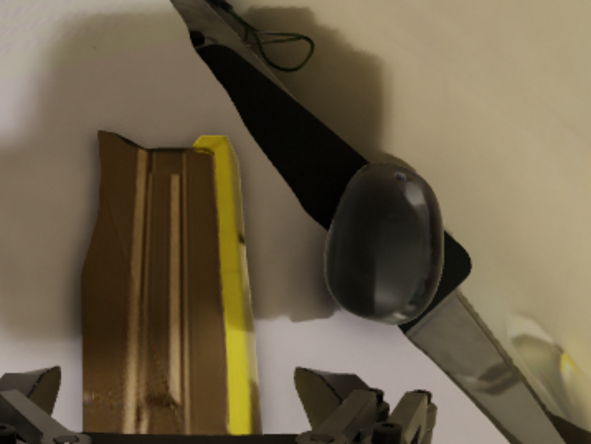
the point at [129, 415] or the black computer mouse at [392, 223] nearer to camera

point at [129, 415]

Range to the point at [327, 208]? In mm, please. Leave out the unit.

332

dist the point at [263, 301] to the brown grooved slab at [185, 360]? In mm, please. Leave out the unit.

50

Does the camera see the point at [241, 96] from a shorter distance than the brown grooved slab at [185, 360]?

No.

Camera-to-point at [299, 119] range? In mm, please. Leave out the unit.

371

